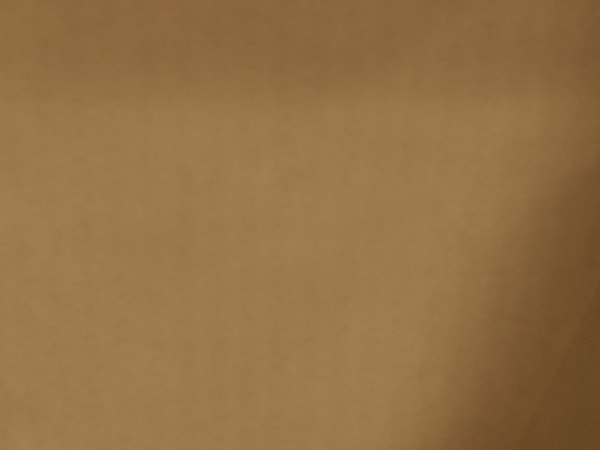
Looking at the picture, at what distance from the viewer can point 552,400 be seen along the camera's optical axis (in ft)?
1.268

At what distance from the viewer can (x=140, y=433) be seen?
0.375 meters

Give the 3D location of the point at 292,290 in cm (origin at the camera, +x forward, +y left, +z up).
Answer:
(35.8, 0.2, -1.5)

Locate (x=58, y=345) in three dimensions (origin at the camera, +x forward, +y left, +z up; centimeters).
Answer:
(35.7, 5.7, -2.8)

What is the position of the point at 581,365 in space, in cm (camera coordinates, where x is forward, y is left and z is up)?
(38.2, -6.9, -3.4)

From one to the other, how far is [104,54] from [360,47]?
0.179 feet

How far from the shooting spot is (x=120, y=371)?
0.364m

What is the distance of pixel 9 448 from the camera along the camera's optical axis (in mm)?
372

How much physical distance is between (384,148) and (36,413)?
0.107 m

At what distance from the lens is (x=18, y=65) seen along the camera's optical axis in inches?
12.44

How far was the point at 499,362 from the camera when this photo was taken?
0.378 meters

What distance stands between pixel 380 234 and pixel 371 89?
3.8 cm

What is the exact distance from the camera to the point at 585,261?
1.196 ft

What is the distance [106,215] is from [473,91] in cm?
8.6

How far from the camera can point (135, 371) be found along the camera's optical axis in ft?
1.195

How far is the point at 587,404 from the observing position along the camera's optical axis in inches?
15.31
